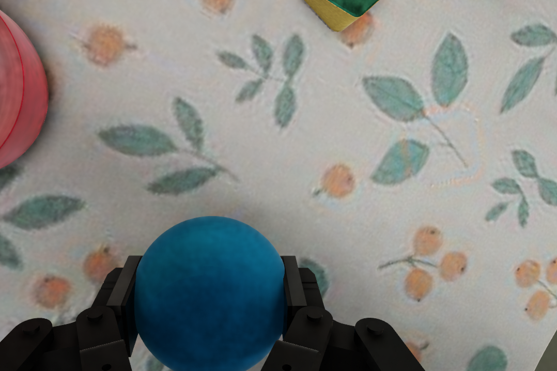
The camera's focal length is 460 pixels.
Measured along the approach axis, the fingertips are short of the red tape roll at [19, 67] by 5.5 centimetres.
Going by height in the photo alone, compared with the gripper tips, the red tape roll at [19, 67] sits higher.
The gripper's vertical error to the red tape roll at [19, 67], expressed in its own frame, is 8.0 centimetres up.
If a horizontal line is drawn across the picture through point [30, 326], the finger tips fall above it.
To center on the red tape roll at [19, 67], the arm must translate left.
